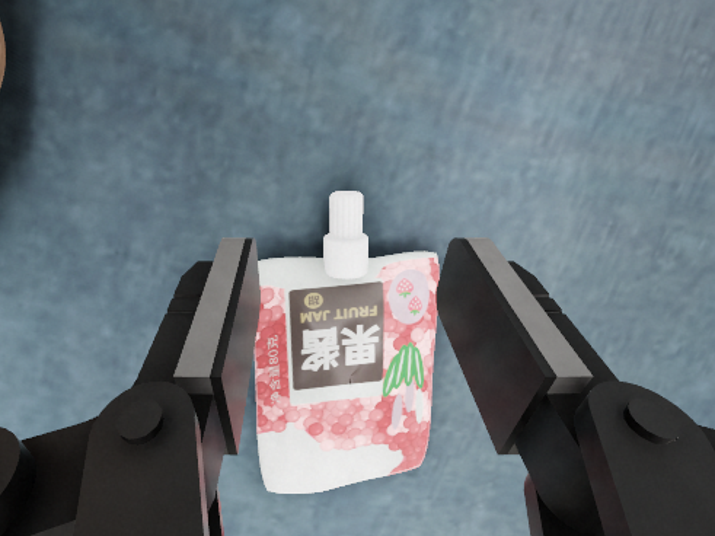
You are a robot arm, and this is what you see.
The lateral correction needed for the spot at pixel [373, 172] is to the right.
From the viewpoint of this photo, the red white spouted pouch seen at [345, 303] is six inches away.
The approach-axis offset between the TCP and the spot at pixel [373, 172] is three inches.
